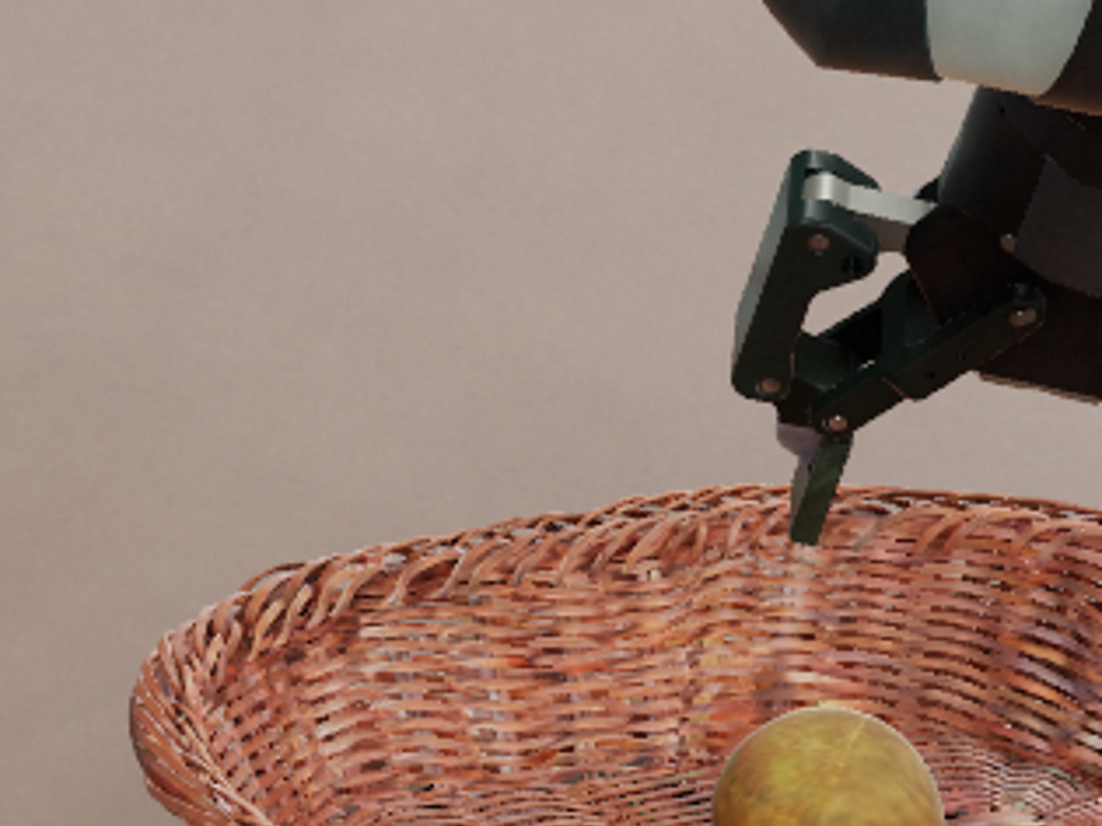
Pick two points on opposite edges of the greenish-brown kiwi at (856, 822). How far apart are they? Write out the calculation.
Real size ≈ 5.8 cm
Edges: (710, 822), (944, 822)
Size in pixels = 944 − 710 = 234 px
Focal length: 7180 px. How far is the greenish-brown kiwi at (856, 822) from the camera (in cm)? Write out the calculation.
Distance = focal length × real size / size in pixels = 7180 × 5.8 / 234 = 178.0 cm
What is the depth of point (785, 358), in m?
1.688
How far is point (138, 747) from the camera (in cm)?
176.5
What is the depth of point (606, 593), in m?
1.898
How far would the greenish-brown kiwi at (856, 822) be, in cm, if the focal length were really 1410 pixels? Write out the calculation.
Distance = focal length × real size / size in pixels = 1410 × 5.8 / 234 = 34.9 cm
